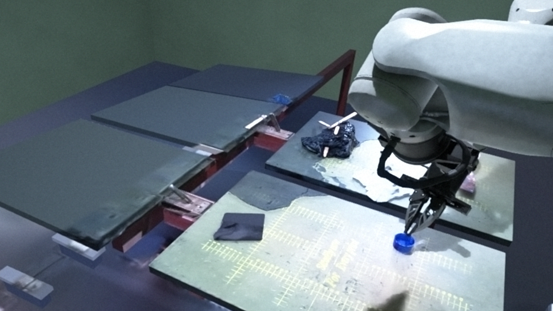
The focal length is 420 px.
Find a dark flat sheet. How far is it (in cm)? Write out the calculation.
Pixel: (231, 221)
Endpoints: (219, 226), (263, 226)
Span in pixels = 263 - 219 = 44 px
True span ≈ 9.4 cm
Distance = focal length × true span / span in pixels = 420 × 9.4 / 44 = 89.7 cm
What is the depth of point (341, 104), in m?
2.334
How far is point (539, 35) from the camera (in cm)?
31.9
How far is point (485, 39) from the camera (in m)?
0.336
